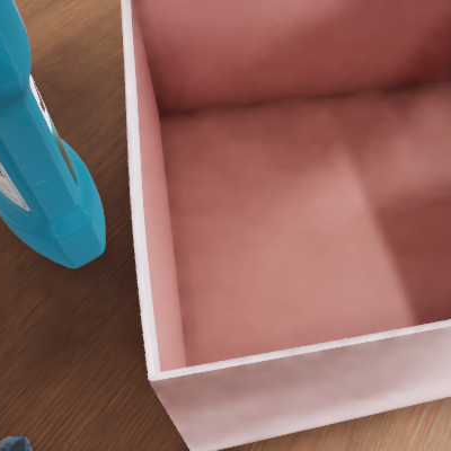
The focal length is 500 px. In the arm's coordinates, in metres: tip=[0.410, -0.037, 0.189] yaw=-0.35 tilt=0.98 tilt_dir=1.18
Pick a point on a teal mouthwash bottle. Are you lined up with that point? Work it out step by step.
Teal mouthwash bottle: pixel (51, 200)
Where the gripper would land, going straight down: below the image
Error right in the image ≈ -0.086 m
Error up in the image ≈ 0.105 m
Image right, in the arm's axes = (cos(yaw), sin(yaw)) = (cos(-0.35), sin(-0.35)) = (0.939, -0.343)
Image up, in the arm's axes = (-sin(yaw), cos(yaw)) = (0.343, 0.939)
Move = error right × image right + error up × image up = -0.086 × (0.939, -0.343) + 0.105 × (0.343, 0.939) = (-0.045, 0.128) m
Goal = tip + move = (0.410, -0.037) + (-0.045, 0.128) = (0.365, 0.091) m
Length of the move = √((-0.045)² + 0.128²) = 0.136 m
Lined up (within 0.02 m)? 0.136 ≥ 0.02, so no
